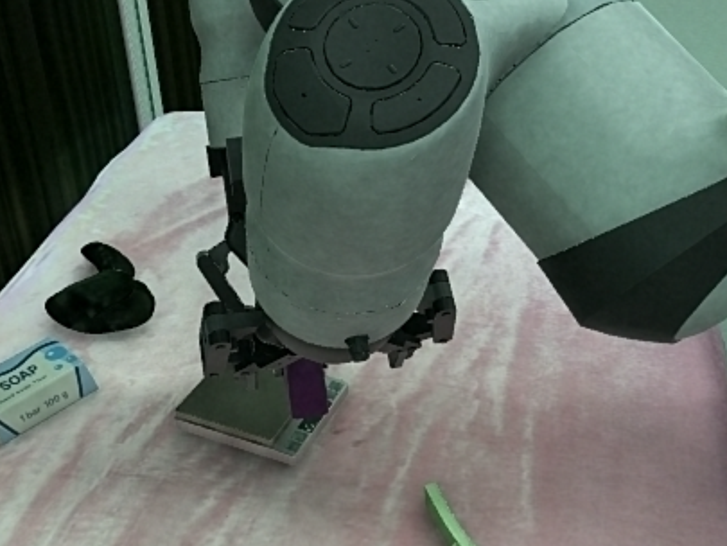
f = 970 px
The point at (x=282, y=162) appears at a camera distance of 32.2 centimeters.
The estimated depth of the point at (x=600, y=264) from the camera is 35.2 centimeters.
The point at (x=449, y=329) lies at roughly 56.3 centimeters from the camera.
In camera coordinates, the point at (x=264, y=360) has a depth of 54.7 centimeters.
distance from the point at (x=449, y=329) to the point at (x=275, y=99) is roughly 27.5 centimeters
